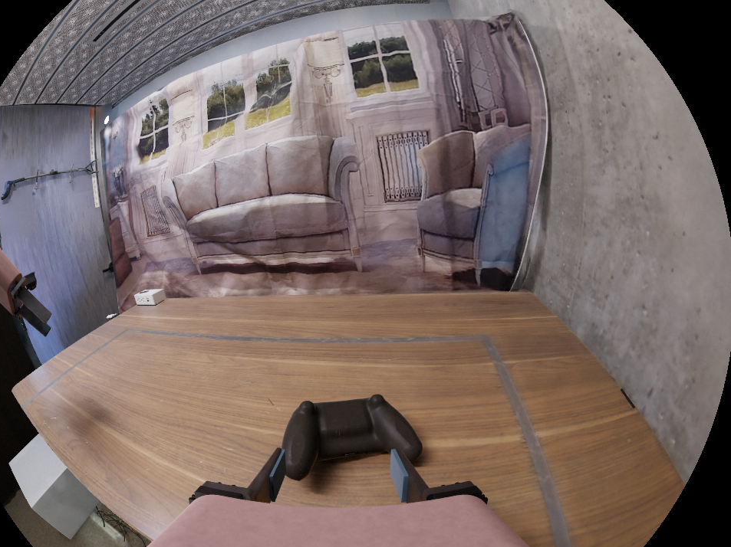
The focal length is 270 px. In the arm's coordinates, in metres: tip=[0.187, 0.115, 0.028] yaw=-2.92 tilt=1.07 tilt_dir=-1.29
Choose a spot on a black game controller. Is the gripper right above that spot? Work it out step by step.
Black game controller: at (311, 420)
Spot straight below the gripper: (349, 517)
Error right in the image ≈ -0.038 m
Error up in the image ≈ 0.101 m
Image right, in the arm's axes = (cos(yaw), sin(yaw)) = (cos(-2.92), sin(-2.92)) = (-0.976, -0.220)
Image up, in the arm's axes = (-sin(yaw), cos(yaw)) = (0.220, -0.976)
Move = error right · image right + error up · image up = -0.038 · (-0.976, -0.220) + 0.101 · (0.220, -0.976) = (0.059, -0.090) m
Goal = tip + move = (0.187, 0.115) + (0.059, -0.090) = (0.246, 0.025) m
Distance to move = √(0.059² + (-0.090)²) = 0.108 m
Lined up (within 0.02 m)? 0.108 ≥ 0.02, so no
